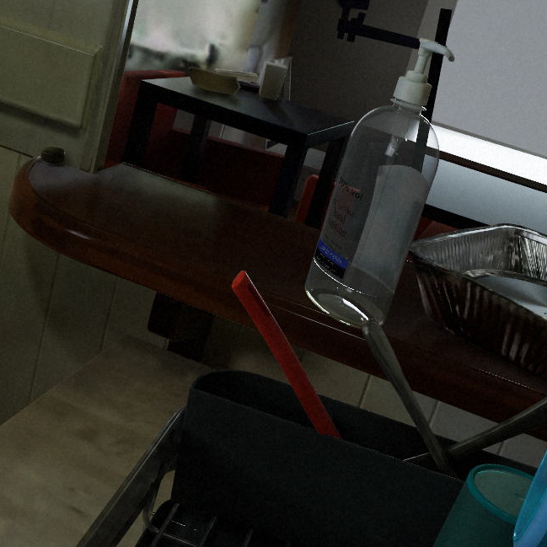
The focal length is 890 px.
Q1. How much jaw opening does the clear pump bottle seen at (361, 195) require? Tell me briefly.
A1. Looks like 3.5 in.

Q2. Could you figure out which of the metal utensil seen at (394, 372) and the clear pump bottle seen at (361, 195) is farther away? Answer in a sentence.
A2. The more distant is the clear pump bottle.

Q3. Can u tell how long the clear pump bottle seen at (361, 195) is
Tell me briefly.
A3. Roughly 8.3 in at its longest.

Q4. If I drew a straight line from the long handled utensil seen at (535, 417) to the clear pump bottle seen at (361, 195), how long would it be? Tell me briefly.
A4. Looks like 10.5 in.

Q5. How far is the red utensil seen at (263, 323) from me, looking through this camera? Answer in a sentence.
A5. The depth is 23.9 in.

